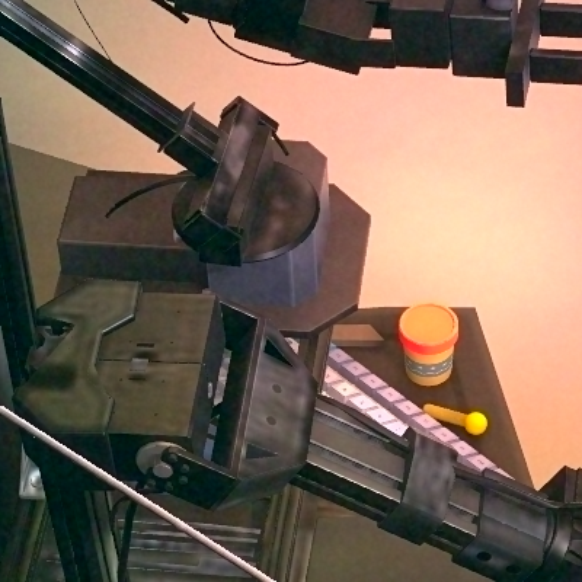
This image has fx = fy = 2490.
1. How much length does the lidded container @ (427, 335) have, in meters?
0.06 meters
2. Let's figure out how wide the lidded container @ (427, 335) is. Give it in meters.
0.04 meters
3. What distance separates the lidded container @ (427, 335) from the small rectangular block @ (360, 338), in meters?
0.08 meters
